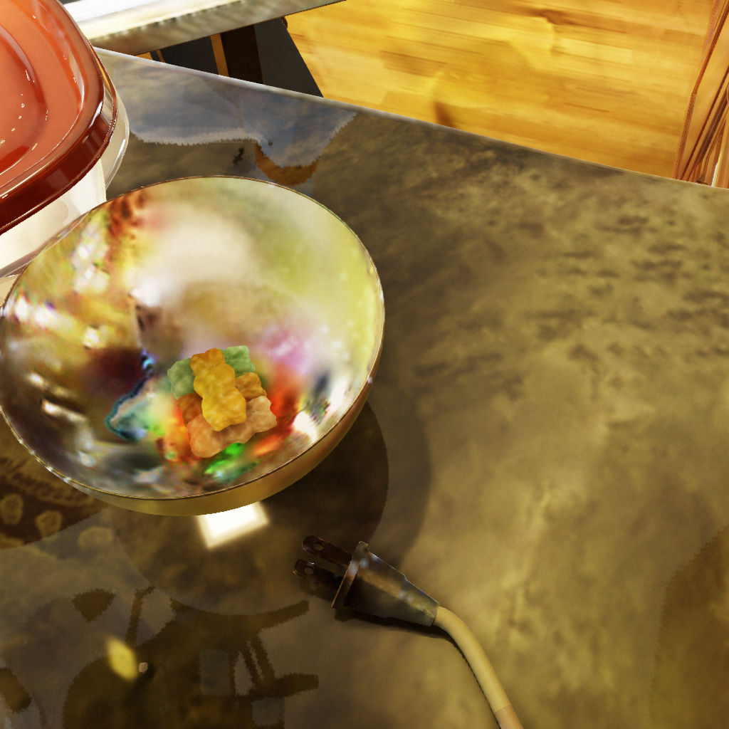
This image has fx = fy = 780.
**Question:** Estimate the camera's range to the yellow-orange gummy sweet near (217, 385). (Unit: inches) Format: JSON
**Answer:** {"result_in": 10.7}

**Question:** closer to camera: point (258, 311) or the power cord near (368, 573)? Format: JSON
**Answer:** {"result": "power cord near (368, 573)"}

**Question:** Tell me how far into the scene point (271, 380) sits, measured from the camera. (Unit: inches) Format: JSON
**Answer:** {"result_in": 11.5}

